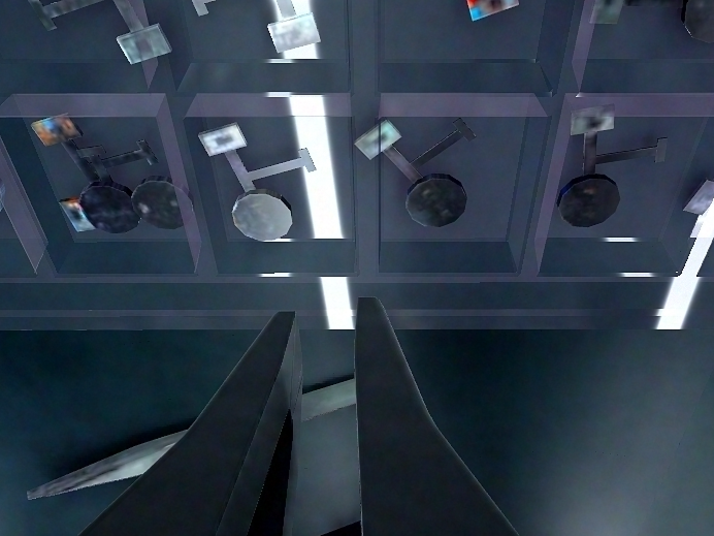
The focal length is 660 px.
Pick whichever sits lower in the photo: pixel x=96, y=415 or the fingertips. pixel x=96, y=415
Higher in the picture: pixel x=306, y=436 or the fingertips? the fingertips
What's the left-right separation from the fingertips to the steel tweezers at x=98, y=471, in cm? 7.9 cm to the left
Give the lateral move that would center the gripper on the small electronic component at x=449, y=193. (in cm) 2.3 cm to the right
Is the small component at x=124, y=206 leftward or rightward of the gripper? left
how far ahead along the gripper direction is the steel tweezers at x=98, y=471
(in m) around 0.037 m
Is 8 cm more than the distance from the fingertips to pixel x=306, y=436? no
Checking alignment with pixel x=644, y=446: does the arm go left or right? right
